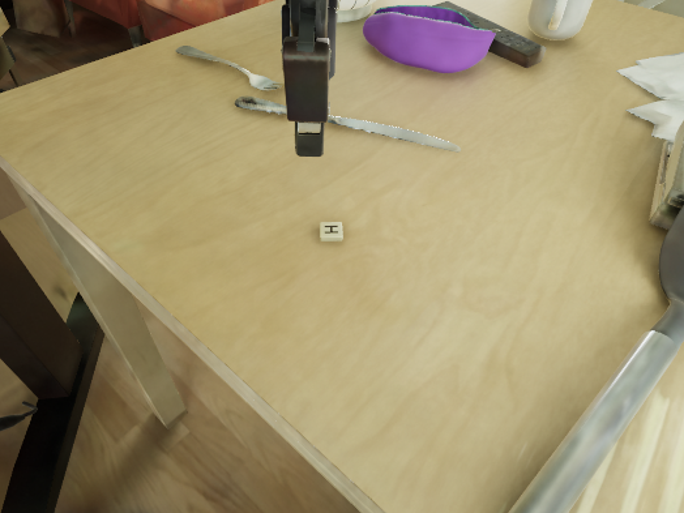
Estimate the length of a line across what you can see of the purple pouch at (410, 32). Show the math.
Physical size ≈ 17.2 cm
Opposite edges: (364, 22), (488, 50)
Apparent size = √((488 − 364)² + (50 − 22)²) = 127 px
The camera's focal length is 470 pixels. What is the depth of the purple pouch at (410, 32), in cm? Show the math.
Distance from the camera = focal length × physical size ÷ apparent size = 470 × 17.2 ÷ 127 = 63.7 cm
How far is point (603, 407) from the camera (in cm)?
26.6
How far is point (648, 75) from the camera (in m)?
0.61
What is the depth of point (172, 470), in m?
0.97
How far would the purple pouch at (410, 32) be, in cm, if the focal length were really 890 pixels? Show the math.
Distance from the camera = focal length × physical size ÷ apparent size = 890 × 17.2 ÷ 127 = 120.5 cm
